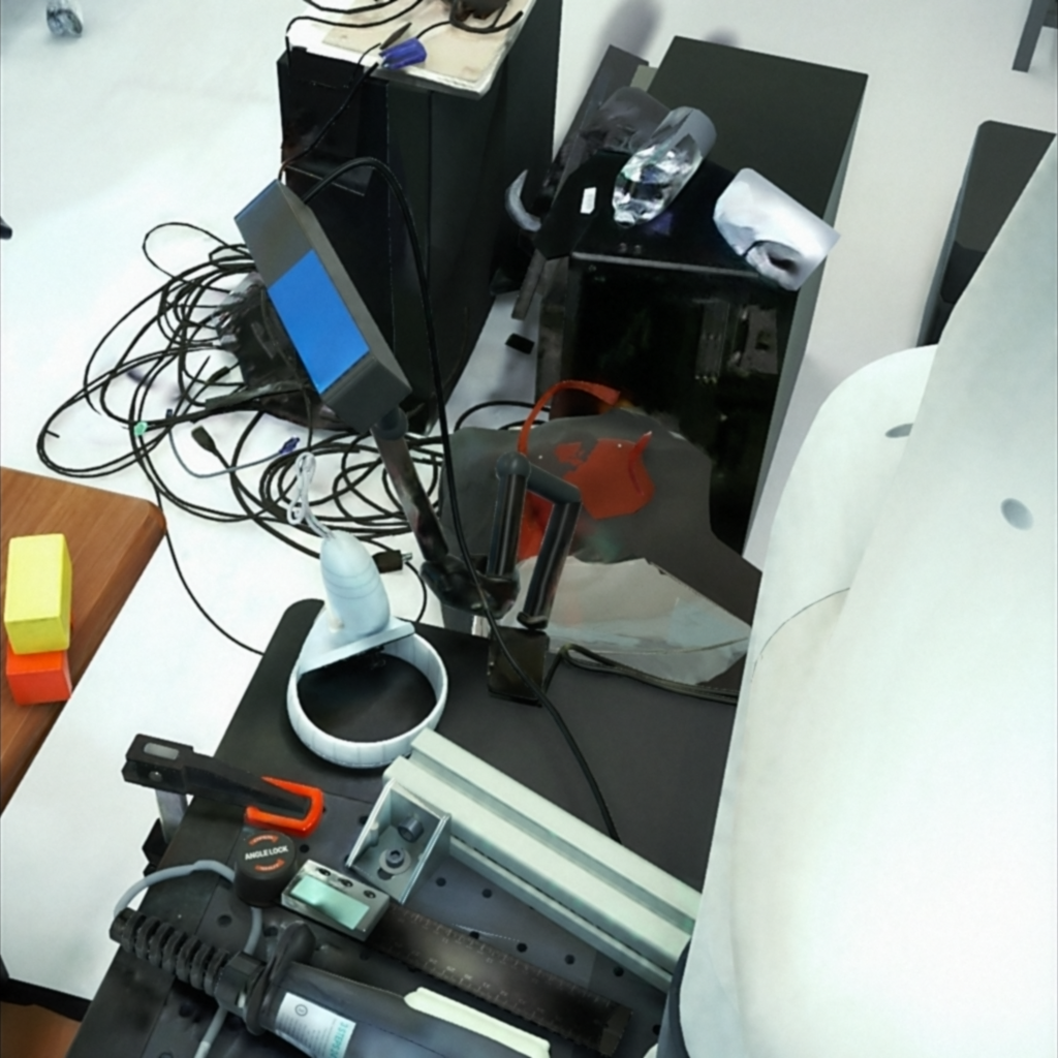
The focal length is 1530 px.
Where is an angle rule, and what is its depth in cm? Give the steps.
Position in the image: (401, 927)
Edges: (235, 854), (616, 1045)
Span in the image = √((616 - 235)² + (1045 - 854)²) = 426 px
Real span ≈ 21.4 cm
Distance from the camera = focal length · real span / span in the image = 1530 · 21.4 / 426 = 76.9 cm
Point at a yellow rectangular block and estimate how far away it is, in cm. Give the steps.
Position in the image: (45, 595)
Edges: (36, 652), (40, 535)
Span in the image = √((40 - 36)² + (652 - 535)²) = 117 px
Real span ≈ 6.6 cm
Distance from the camera = focal length · real span / span in the image = 1530 · 6.6 / 117 = 86.3 cm
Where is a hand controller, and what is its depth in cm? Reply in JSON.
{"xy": [349, 634], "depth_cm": 86.7}
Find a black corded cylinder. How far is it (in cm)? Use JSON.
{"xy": [298, 1018], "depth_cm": 72.7}
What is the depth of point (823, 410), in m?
0.493
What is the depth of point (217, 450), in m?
2.024
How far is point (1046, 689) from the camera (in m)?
0.324
